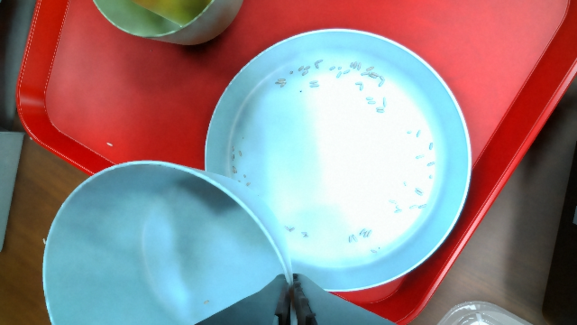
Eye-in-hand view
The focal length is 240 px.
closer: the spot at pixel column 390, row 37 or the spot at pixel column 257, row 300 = The spot at pixel column 257, row 300
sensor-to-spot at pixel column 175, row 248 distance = 15.1 cm
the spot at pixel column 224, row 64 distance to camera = 20.6 cm
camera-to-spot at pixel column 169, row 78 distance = 21.9 cm
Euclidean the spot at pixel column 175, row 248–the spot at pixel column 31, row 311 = 30.1 cm
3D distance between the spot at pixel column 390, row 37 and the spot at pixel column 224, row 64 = 13.1 cm
